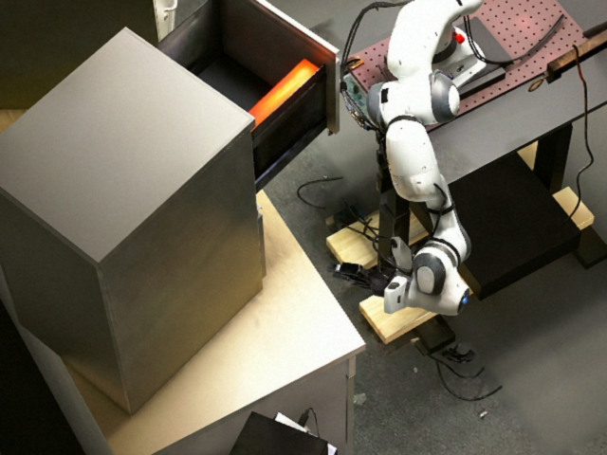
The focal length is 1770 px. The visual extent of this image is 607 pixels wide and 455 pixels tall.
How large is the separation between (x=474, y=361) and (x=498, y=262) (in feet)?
0.977

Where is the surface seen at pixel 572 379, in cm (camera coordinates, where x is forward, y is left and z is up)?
(510.3, -77.6, -43.9)

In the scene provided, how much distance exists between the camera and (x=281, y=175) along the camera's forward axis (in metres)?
5.505

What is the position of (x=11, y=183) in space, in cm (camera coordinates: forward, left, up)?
(361.5, 59.6, 9.0)

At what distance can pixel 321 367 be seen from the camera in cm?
414.3

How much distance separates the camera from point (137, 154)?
364.7 centimetres

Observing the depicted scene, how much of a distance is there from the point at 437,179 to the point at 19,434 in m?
1.631

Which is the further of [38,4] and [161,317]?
[38,4]

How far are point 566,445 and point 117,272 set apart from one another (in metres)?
1.866

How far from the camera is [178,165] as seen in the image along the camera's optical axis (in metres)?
3.631

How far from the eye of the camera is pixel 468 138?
4469mm

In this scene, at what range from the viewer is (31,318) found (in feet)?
13.484

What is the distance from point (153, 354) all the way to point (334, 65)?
0.765 meters

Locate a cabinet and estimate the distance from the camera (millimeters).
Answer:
(137, 152), 3651 millimeters

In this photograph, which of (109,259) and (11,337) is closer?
(109,259)

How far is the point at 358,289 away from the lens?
5279mm

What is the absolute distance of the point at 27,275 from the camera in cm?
389.9

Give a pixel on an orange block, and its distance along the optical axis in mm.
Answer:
[260,114], 3824 mm

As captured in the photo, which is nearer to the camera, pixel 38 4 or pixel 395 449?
pixel 38 4
